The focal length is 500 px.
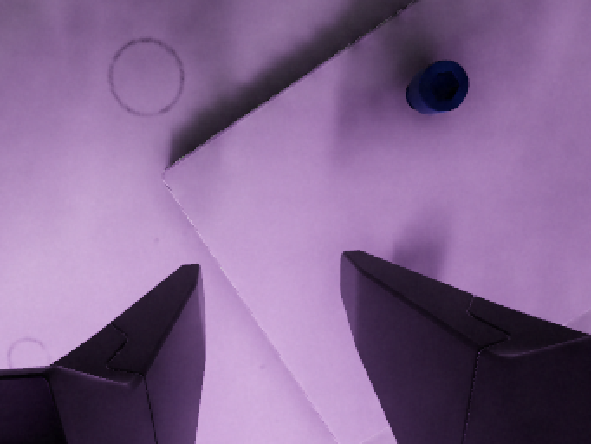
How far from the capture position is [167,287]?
90 millimetres

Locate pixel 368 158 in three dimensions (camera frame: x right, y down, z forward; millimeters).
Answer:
(19, -18, 151)

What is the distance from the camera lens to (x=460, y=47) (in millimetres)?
153

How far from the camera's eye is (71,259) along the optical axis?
153mm

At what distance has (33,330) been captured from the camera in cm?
15.3

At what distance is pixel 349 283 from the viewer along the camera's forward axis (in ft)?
0.347

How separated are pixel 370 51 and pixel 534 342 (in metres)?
0.104

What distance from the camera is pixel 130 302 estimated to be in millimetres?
157

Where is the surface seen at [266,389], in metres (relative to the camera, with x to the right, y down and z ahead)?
(-0.011, 0.058, 0.168)

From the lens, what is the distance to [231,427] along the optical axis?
0.167 metres

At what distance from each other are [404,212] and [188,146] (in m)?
0.069

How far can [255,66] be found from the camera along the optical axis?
0.515ft

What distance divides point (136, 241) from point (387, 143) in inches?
3.25

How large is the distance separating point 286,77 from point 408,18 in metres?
0.037

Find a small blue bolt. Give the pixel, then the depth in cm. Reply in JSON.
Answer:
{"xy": [435, 97], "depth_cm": 14.3}
